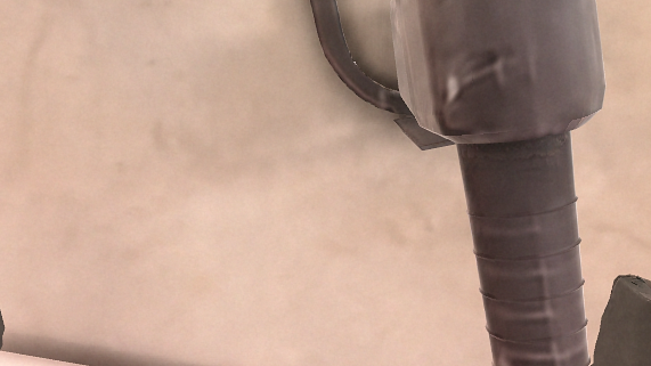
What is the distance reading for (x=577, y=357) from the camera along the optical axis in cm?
18.9

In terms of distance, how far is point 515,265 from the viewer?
0.183 m

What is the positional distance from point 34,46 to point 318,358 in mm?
207

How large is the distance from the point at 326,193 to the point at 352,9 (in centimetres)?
8.8

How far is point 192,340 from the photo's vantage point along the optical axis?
1.032 ft

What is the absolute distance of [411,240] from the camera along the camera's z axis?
30.5cm

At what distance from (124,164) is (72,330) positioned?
0.093m

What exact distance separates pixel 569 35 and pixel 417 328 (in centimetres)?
19.8

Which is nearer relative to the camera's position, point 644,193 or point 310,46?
point 310,46

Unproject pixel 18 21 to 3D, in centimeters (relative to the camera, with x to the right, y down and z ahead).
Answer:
(-13.8, -7.3, 27.0)

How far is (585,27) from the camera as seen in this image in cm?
16.3

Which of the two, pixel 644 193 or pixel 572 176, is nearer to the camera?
pixel 572 176

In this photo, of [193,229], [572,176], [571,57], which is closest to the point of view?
[571,57]

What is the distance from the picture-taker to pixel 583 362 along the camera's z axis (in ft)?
0.627

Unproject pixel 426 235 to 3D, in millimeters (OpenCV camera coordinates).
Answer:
(51, 27, 305)

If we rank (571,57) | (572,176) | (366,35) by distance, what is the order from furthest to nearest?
(366,35) → (572,176) → (571,57)

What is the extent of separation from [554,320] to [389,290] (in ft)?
0.436

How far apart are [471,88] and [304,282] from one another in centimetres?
17.1

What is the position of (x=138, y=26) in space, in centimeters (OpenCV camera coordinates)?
(-8.5, -7.1, 27.3)

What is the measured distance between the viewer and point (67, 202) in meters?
0.293

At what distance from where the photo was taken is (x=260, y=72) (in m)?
0.280

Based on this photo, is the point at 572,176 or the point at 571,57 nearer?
the point at 571,57

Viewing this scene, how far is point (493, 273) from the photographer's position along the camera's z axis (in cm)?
18.9
